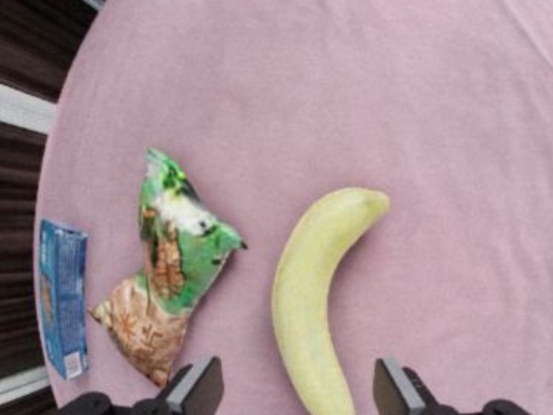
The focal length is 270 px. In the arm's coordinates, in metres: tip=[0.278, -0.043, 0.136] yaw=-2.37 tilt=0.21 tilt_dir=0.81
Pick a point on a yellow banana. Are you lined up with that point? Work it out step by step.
Yellow banana: at (317, 263)
Spot straight below the gripper: (319, 330)
Gap right in the image ~ 0.000 m
Gap up in the image ~ 0.042 m
Image right, in the arm's axes = (cos(yaw), sin(yaw)) = (cos(-2.37), sin(-2.37)) = (-0.717, -0.697)
Image up, in the arm's axes = (-sin(yaw), cos(yaw)) = (0.697, -0.717)
Move = gap right * image right + gap up * image up = 0.000 * (-0.717, -0.697) + 0.042 * (0.697, -0.717) = (0.029, -0.030) m
New position = tip + move = (0.278, -0.043) + (0.029, -0.030) = (0.307, -0.073) m
Distance to move = sqrt(0.029**2 + (-0.030)**2) = 0.042 m
Lined up (within 0.02 m)? 0.042 >= 0.02, so no
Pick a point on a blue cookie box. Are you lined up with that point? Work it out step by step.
Blue cookie box: at (53, 268)
Spot straight below the gripper: (319, 330)
Gap right in the image ~ -0.277 m
Gap up in the image ~ 0.007 m
Image right, in the arm's axes = (cos(yaw), sin(yaw)) = (cos(-2.37), sin(-2.37)) = (-0.717, -0.697)
Image up, in the arm's axes = (-sin(yaw), cos(yaw)) = (0.697, -0.717)
Move = gap right * image right + gap up * image up = -0.277 * (-0.717, -0.697) + 0.007 * (0.697, -0.717) = (0.203, 0.188) m
New position = tip + move = (0.278, -0.043) + (0.203, 0.188) = (0.481, 0.145) m
Distance to move = sqrt(0.203**2 + 0.188**2) = 0.277 m
Lined up (within 0.02 m)? 0.277 >= 0.02, so no
